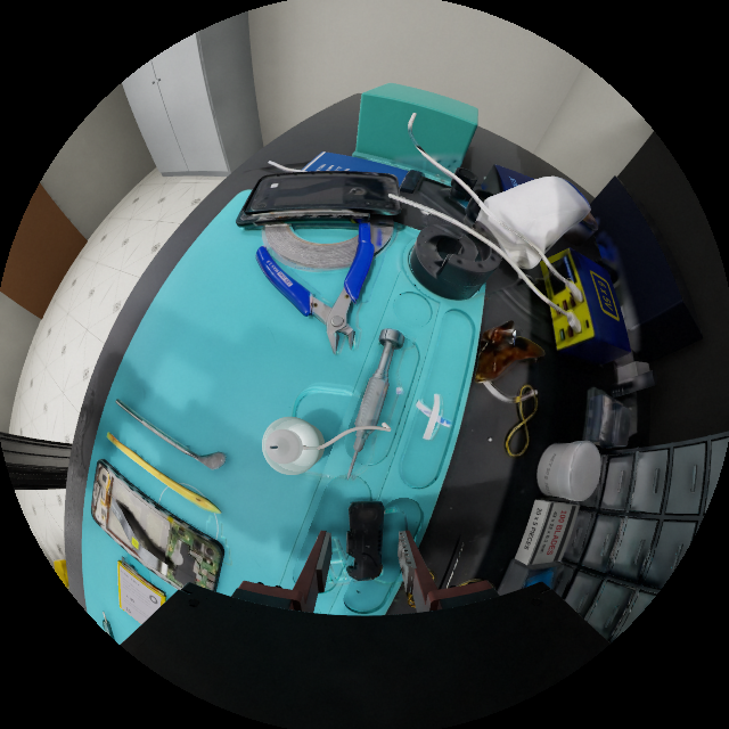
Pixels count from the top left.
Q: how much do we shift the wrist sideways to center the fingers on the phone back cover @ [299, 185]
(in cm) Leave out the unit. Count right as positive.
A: -7.0
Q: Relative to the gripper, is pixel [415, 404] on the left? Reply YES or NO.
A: NO.
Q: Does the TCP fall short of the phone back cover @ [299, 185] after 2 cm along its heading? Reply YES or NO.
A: YES.
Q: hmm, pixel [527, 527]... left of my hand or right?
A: right
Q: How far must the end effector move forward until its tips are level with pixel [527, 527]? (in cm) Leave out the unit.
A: 3.4
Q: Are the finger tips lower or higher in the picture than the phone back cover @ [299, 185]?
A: Lower.
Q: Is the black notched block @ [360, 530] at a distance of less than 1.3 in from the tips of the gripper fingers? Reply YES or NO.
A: YES.
